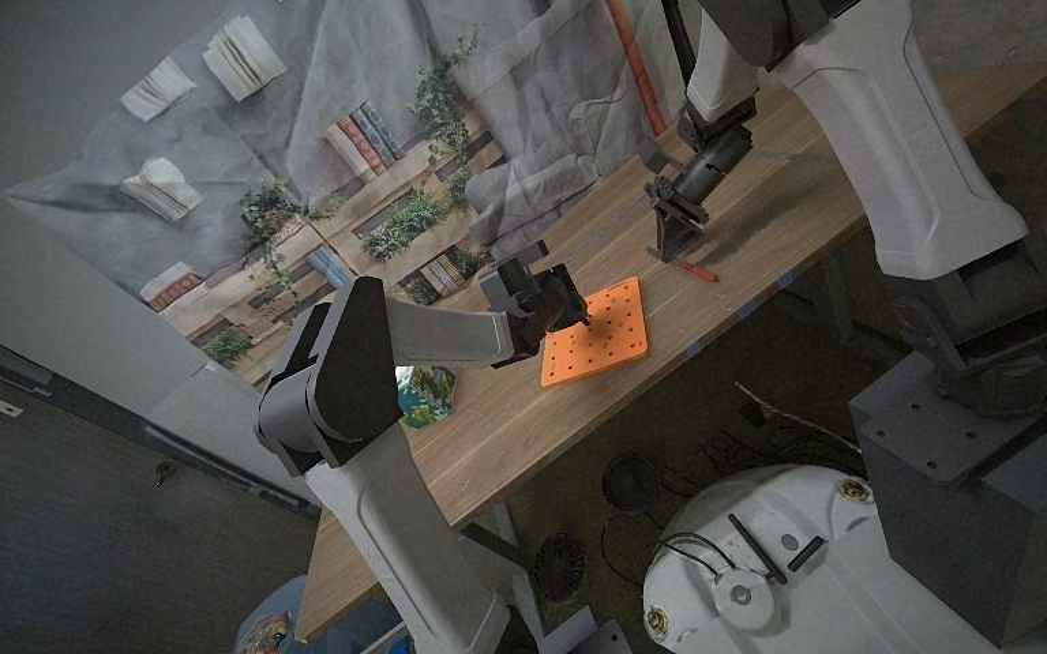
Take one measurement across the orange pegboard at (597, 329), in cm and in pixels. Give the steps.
Physical span ≈ 20.6 cm
Opposite edges: (545, 347), (644, 314)
Span in pixels = √((644 − 545)² + (347 − 314)²) = 104 px
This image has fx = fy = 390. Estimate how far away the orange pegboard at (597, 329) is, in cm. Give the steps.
Distance from the camera = focal length × physical span ÷ span in pixels = 390 × 20.6 ÷ 104 = 77.3 cm
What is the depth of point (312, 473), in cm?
27.4
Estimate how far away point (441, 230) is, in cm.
110.7
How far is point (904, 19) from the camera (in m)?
0.247
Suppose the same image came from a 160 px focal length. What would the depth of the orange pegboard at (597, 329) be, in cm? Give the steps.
Distance from the camera = focal length × physical span ÷ span in pixels = 160 × 20.6 ÷ 104 = 31.7 cm
